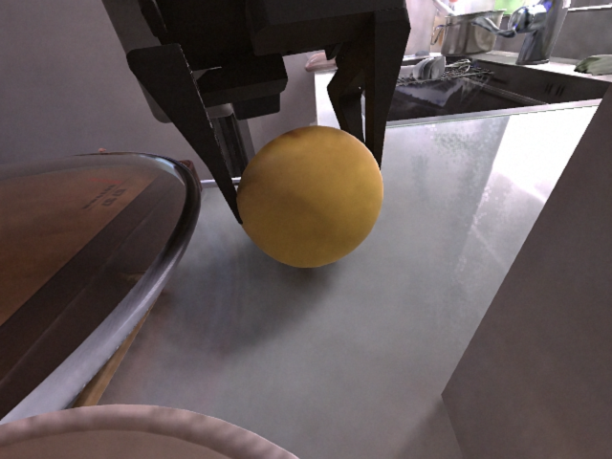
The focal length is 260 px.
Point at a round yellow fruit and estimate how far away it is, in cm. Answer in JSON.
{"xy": [332, 188], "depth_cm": 10.5}
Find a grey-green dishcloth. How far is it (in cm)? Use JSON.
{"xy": [601, 64], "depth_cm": 43.5}
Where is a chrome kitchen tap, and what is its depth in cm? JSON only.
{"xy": [524, 19], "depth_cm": 51.3}
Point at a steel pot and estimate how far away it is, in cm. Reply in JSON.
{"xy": [476, 43], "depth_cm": 73.9}
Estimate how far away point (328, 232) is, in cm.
10.8
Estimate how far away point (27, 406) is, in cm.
7.2
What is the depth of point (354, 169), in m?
0.112
